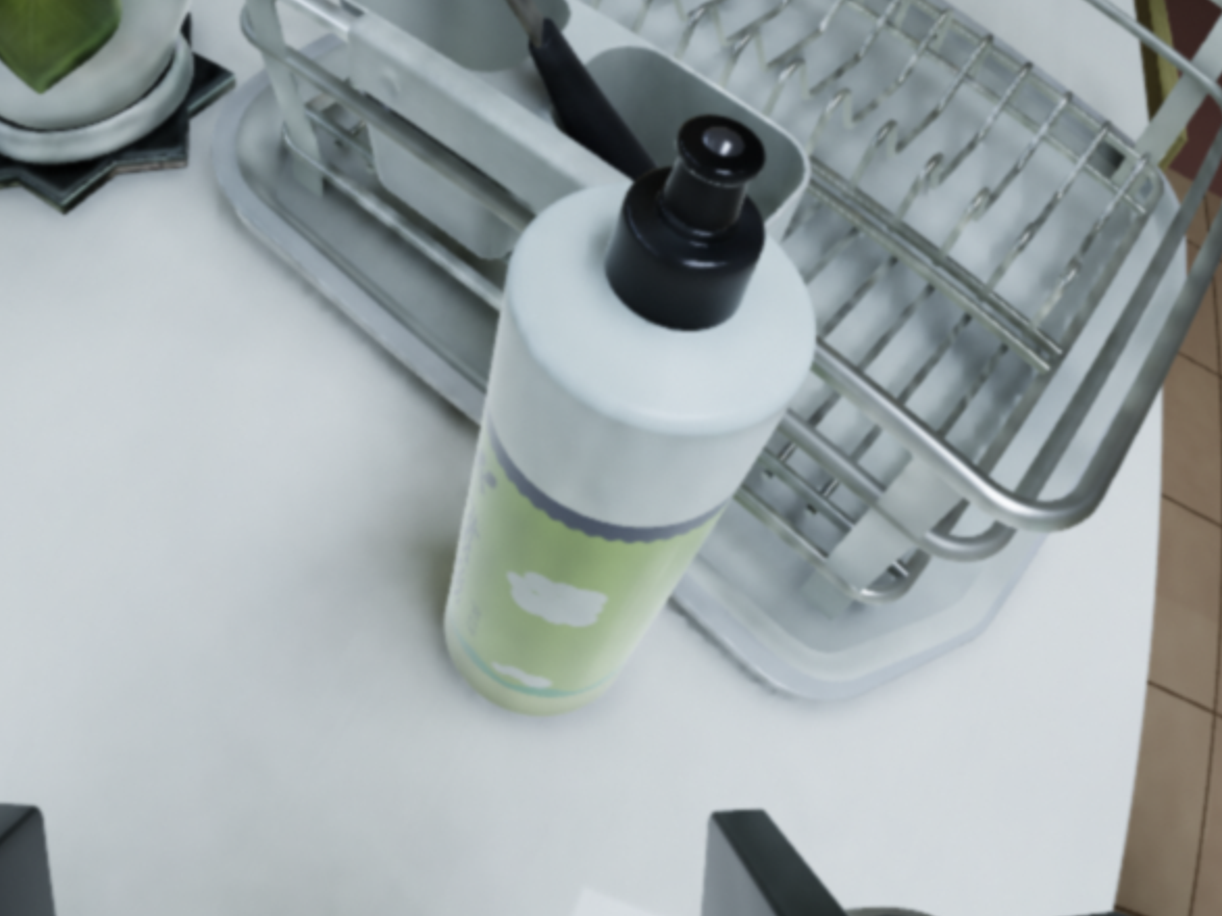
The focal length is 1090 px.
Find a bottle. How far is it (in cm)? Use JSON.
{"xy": [602, 548], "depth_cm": 23.2}
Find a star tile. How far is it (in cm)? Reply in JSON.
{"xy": [150, 150], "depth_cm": 43.0}
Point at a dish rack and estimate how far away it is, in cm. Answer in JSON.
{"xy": [885, 533], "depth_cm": 29.4}
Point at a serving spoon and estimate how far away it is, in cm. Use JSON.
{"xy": [588, 113], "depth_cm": 27.5}
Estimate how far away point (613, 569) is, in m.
0.241
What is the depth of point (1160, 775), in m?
1.298
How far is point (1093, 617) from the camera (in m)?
0.375
